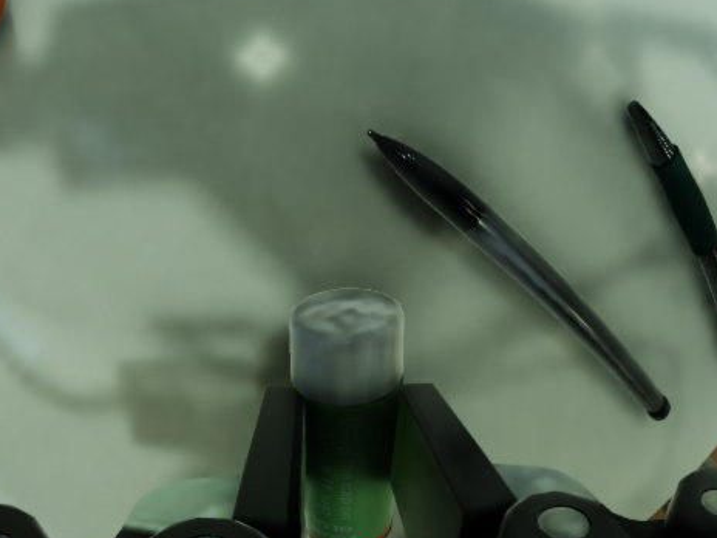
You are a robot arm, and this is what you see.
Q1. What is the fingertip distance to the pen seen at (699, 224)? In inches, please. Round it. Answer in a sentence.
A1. Measured at the fingertips, my distance to the pen seen at (699, 224) is 4 inches.

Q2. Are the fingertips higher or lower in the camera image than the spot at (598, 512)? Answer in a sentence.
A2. The fingertips are higher in the camera image.

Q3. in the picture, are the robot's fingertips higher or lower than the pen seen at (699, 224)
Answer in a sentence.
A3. The robot's fingertips are lower in the picture.

